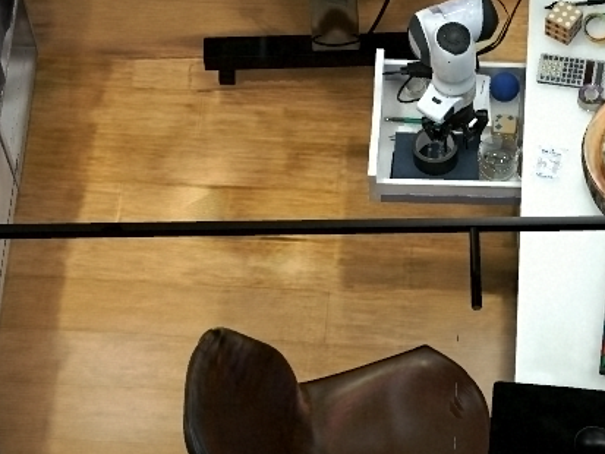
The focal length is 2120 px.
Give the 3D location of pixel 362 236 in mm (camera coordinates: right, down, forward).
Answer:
(140, 22, 4952)

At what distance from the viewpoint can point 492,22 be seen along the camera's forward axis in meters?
4.21

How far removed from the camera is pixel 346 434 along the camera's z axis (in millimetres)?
4184

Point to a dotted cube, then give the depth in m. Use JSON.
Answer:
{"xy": [564, 21], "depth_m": 4.265}

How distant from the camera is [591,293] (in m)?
3.99

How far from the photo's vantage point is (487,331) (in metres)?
4.80

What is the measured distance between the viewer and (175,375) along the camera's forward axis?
478.0 cm

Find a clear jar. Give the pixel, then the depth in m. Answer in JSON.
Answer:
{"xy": [488, 170], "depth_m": 4.397}

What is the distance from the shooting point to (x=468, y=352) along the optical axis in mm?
4775

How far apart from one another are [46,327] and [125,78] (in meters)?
0.71

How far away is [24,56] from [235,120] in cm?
55.4

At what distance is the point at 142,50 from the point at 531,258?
5.132 feet

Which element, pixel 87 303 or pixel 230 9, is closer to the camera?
pixel 87 303

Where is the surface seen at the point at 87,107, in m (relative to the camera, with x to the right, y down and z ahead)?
(-0.526, -0.292, 5.187)

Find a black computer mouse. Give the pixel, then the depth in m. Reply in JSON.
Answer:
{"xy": [595, 437], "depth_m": 3.790}

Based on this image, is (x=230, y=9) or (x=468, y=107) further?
(x=230, y=9)

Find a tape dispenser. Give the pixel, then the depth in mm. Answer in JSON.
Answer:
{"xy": [585, 90], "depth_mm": 4211}

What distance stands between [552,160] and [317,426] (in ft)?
2.30

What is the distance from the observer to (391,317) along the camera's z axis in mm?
4833

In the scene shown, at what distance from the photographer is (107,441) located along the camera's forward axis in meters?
4.70

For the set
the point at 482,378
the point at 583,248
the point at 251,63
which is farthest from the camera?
the point at 251,63
